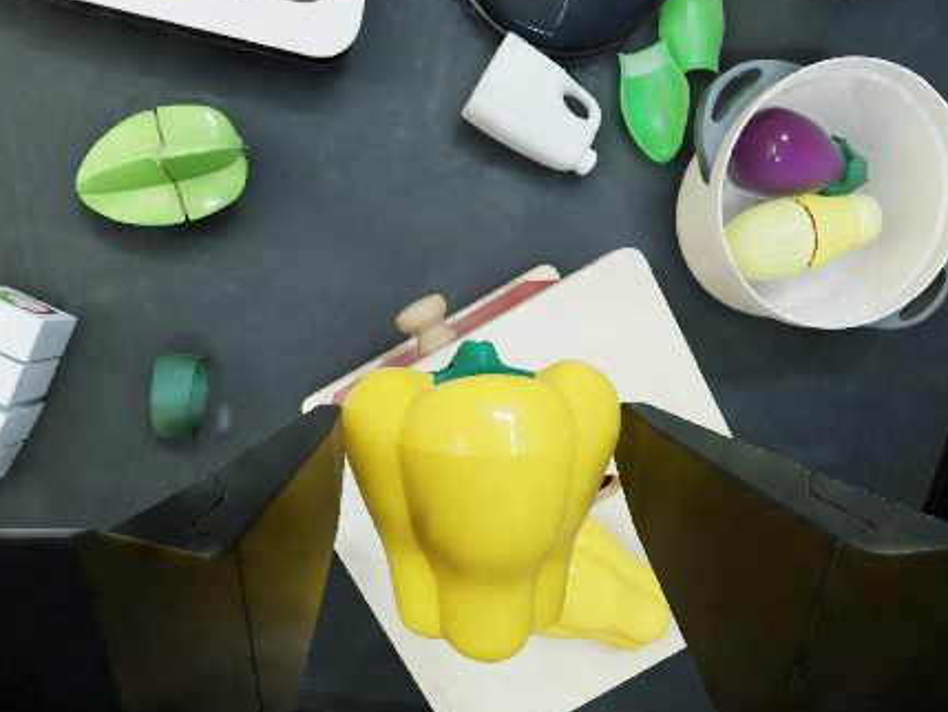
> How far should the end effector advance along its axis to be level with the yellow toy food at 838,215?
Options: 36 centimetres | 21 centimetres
21 centimetres
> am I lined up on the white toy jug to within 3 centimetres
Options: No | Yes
No
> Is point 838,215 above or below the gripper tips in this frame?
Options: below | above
above
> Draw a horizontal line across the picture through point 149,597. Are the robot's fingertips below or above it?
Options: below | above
above
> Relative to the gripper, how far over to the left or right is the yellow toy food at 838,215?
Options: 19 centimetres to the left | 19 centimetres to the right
19 centimetres to the right
